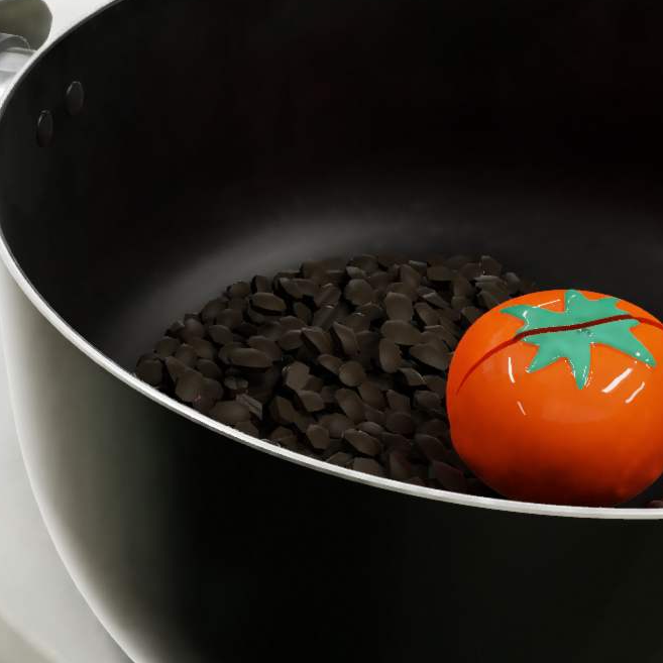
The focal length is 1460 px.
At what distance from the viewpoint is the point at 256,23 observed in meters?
0.418

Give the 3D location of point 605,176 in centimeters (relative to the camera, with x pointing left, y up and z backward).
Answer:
(-8.6, 4.9, -46.2)

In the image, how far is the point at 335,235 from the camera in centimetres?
46.3

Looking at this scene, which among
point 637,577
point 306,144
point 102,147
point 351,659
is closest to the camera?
point 637,577

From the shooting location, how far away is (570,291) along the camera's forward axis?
37.2cm

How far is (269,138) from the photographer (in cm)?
44.3

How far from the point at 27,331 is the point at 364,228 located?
0.659ft

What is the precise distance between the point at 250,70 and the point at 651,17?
0.387 ft

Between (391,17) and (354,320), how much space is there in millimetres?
92

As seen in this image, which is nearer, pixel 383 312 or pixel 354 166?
pixel 383 312

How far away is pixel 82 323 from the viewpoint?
1.317 ft

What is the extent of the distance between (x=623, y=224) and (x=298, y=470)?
0.251 meters

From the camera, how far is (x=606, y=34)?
43.6 cm

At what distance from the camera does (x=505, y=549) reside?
9.30 inches

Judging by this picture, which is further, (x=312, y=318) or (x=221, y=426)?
(x=312, y=318)

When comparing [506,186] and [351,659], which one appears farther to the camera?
[506,186]

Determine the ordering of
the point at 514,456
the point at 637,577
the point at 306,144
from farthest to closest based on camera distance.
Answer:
the point at 306,144, the point at 514,456, the point at 637,577

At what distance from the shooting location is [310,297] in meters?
0.439

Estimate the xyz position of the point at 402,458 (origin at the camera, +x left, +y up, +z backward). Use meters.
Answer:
(-0.018, -0.032, -0.374)

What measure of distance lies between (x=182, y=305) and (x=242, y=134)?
5.4cm

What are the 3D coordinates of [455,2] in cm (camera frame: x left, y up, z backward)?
(-3.7, 9.8, -43.6)

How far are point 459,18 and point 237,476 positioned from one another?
0.762ft

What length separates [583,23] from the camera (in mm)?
436
